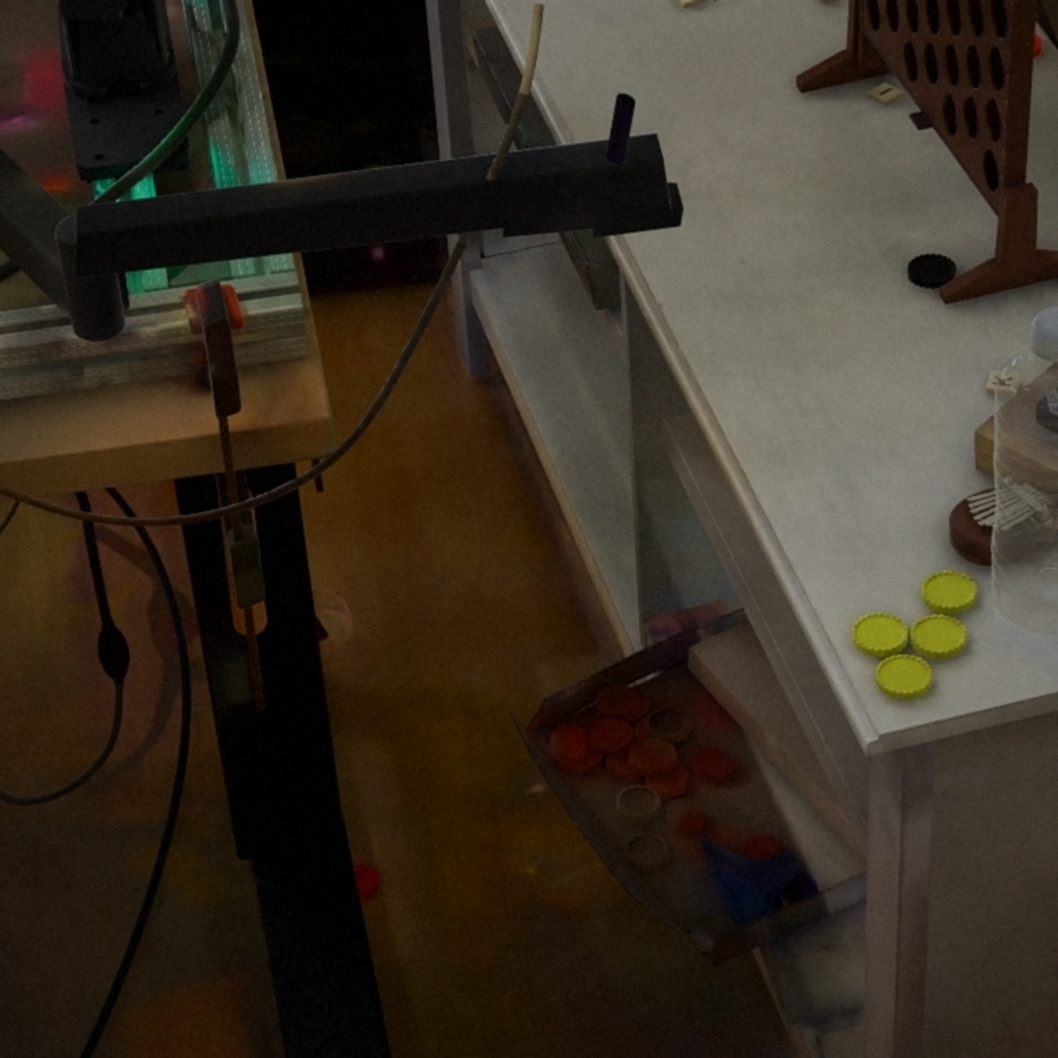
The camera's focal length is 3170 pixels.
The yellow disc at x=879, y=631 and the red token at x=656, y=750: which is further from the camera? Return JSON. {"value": "red token"}
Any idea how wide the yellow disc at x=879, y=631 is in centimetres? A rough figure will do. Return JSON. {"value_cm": 3}
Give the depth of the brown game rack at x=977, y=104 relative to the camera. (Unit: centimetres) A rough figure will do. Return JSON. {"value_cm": 201}
